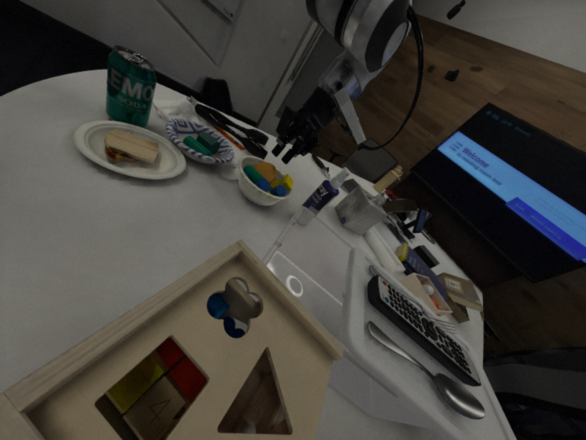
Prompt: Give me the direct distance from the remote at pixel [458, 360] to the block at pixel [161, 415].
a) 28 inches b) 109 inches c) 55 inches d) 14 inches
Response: d

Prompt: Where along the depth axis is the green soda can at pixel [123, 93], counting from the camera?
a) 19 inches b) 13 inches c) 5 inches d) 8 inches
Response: b

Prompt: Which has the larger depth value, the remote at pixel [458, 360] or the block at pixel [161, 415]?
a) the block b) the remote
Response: b

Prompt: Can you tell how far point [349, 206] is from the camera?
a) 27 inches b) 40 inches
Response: a

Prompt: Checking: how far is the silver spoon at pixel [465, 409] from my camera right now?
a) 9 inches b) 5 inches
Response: a

